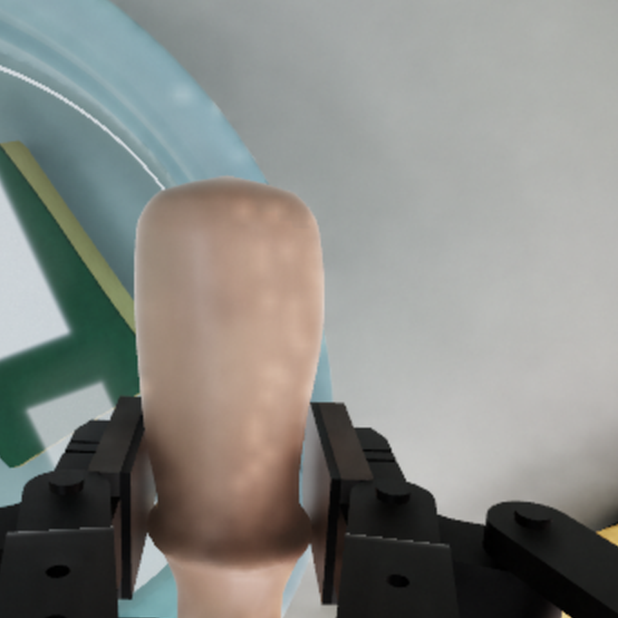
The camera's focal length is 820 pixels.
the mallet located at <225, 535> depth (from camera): 0.132 m
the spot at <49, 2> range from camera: 0.182 m
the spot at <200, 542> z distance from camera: 0.132 m
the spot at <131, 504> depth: 0.122 m
